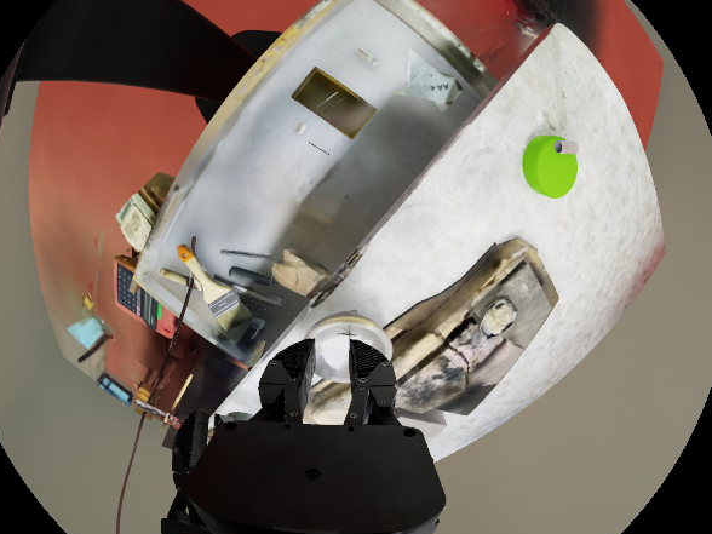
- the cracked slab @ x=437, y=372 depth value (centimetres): 27.3
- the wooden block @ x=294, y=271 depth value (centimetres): 29.7
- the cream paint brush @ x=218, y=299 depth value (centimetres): 49.9
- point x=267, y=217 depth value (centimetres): 45.9
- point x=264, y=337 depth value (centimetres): 58.5
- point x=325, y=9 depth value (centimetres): 27.2
